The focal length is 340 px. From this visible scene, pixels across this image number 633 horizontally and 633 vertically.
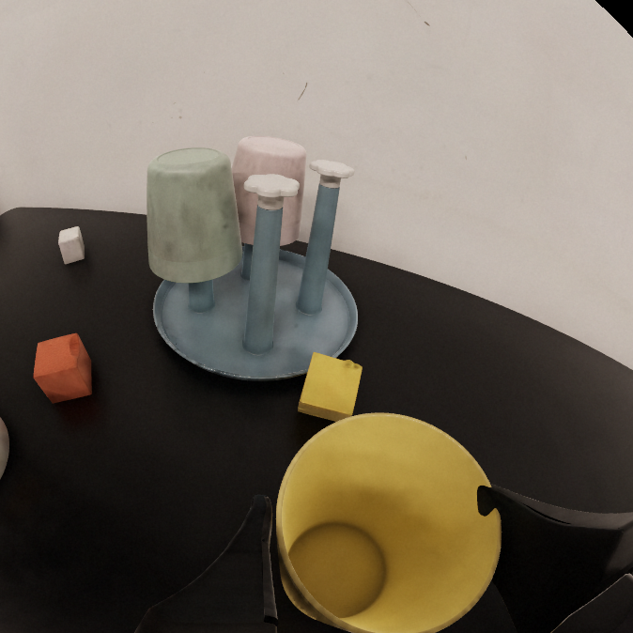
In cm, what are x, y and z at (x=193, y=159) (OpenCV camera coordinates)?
(-7.5, -10.6, 19.6)

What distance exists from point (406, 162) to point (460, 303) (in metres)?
0.172

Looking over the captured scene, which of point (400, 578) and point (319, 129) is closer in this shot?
point (400, 578)

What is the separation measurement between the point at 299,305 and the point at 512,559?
0.258 m

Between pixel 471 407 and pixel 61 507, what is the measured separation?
1.039 ft

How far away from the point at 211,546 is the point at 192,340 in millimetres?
159

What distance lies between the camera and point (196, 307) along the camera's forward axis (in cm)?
28.0

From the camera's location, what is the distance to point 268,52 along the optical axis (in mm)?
282

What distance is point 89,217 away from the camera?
40.7cm

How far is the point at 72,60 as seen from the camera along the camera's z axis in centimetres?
28.0

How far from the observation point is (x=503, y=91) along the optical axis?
0.859 feet

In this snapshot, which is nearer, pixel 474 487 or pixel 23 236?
pixel 474 487

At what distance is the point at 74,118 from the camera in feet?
1.102

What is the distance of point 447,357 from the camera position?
1.002 feet

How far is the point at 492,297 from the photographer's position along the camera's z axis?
1.336ft

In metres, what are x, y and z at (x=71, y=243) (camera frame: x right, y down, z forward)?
(-0.267, -0.093, 0.305)

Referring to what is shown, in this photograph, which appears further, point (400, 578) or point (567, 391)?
point (567, 391)
